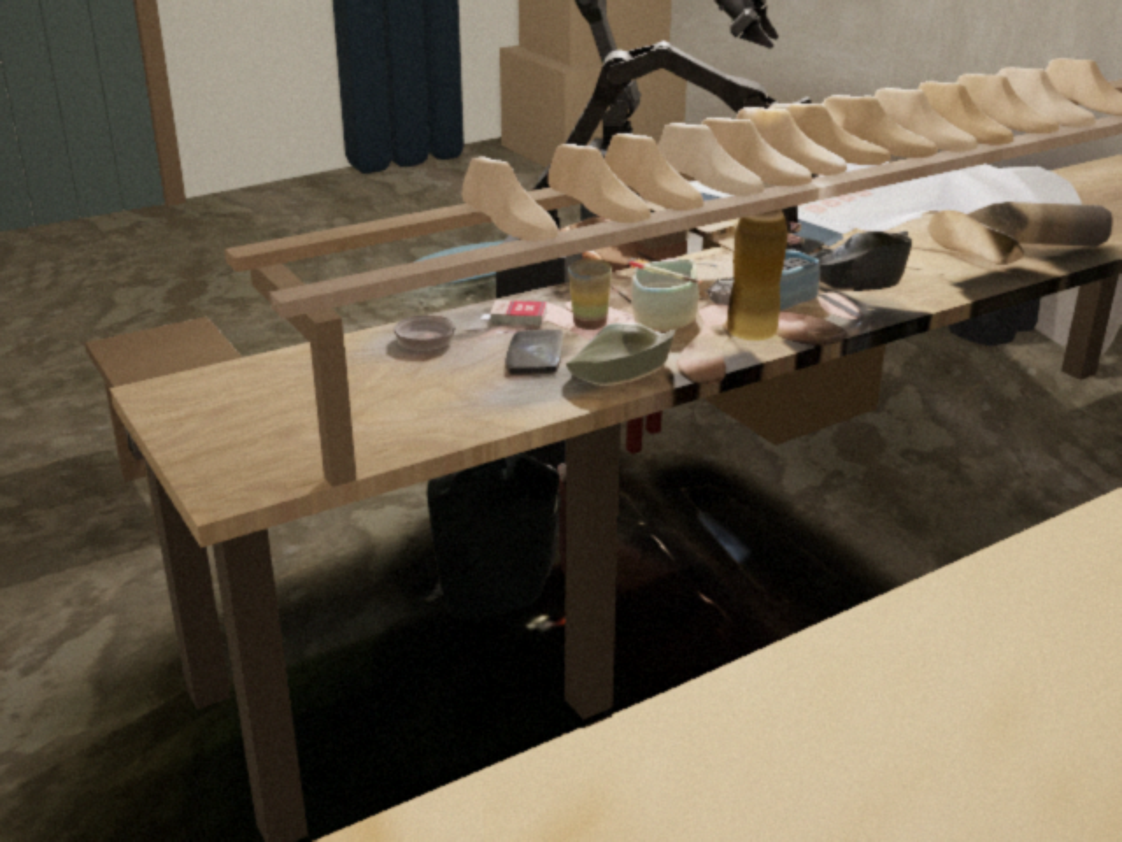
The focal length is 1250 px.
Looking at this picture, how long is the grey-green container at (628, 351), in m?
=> 0.14 meters.
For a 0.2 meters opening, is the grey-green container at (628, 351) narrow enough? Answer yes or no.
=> Yes.
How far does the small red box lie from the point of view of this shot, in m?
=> 2.12 meters.
